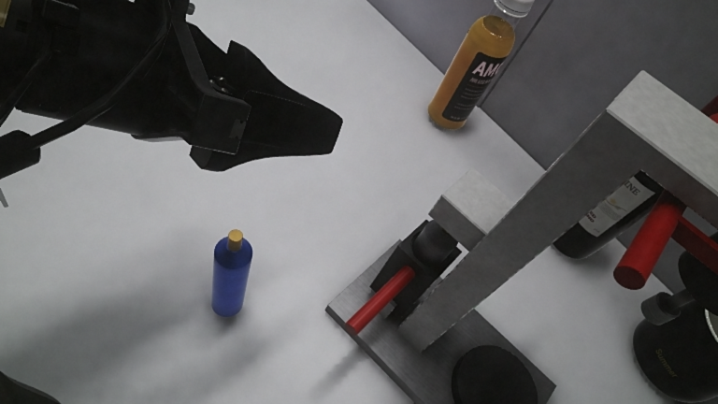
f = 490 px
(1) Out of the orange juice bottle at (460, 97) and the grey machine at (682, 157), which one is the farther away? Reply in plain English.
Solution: That's the orange juice bottle.
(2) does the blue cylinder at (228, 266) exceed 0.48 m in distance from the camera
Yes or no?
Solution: no
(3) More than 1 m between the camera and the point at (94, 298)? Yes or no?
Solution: no
